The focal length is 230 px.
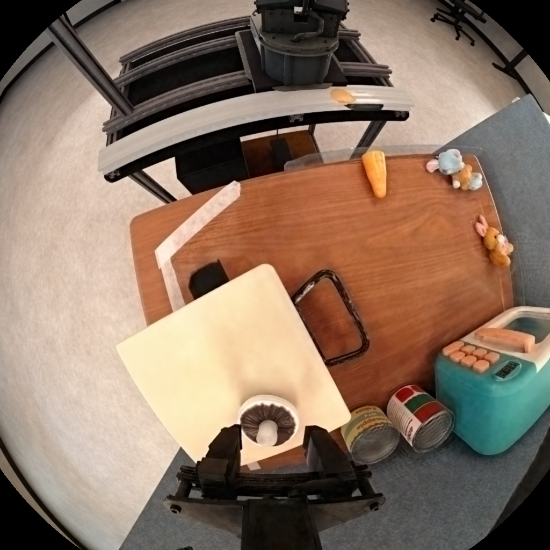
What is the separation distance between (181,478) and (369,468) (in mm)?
266

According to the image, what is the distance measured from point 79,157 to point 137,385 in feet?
5.259

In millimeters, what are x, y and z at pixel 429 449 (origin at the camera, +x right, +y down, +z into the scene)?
(186, 210, 177)

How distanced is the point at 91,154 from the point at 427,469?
5.876 ft

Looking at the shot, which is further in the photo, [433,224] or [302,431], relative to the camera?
[433,224]

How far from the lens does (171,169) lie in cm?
94.0

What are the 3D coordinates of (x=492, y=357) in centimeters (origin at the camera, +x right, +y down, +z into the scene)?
(24.4, 9.3, 16.7)

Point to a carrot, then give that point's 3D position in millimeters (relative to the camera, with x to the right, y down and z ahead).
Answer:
(377,183), at (126, -112, 250)

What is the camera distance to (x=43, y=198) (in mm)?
946

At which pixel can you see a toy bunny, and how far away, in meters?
[497, 244], 0.236 meters

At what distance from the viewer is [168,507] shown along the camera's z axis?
0.190 feet

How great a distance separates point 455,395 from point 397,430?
8.2cm

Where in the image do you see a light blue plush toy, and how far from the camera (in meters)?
(459, 177), 0.251 meters

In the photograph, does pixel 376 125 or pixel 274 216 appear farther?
pixel 376 125

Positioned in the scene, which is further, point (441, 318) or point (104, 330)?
point (104, 330)

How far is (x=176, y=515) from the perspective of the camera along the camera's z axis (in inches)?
6.49

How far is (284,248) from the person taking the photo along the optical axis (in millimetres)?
267

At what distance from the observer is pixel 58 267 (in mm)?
928

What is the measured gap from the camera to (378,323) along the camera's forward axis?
26.3 centimetres

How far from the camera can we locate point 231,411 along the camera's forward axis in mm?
160
